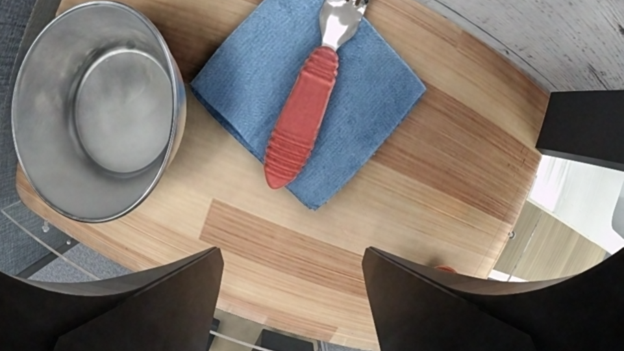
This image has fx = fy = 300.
To line up with the fork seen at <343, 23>, the gripper must shift right.
The side offset from the fingertips to the silver metal bowl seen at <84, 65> works out to 142 mm to the left.
The fingertips would draw even with the fork after a forward move of 104 mm.
Measured from the fingertips, pixel <340, 75> is 105 mm away.
